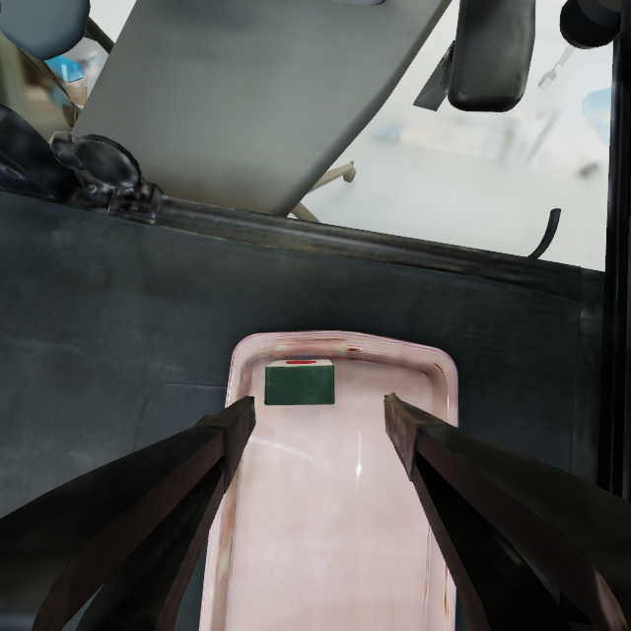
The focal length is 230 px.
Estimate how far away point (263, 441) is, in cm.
15.4
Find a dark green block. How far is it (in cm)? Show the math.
Location: (321, 391)
Endpoints: (265, 382), (334, 382)
Size in pixels = 334 - 265 = 69 px
Physical size ~ 3.6 cm
Distance from the camera = focal length * physical size / size in pixels = 230 * 3.6 / 69 = 12.0 cm
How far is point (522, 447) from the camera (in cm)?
15.9
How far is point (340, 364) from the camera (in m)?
0.16
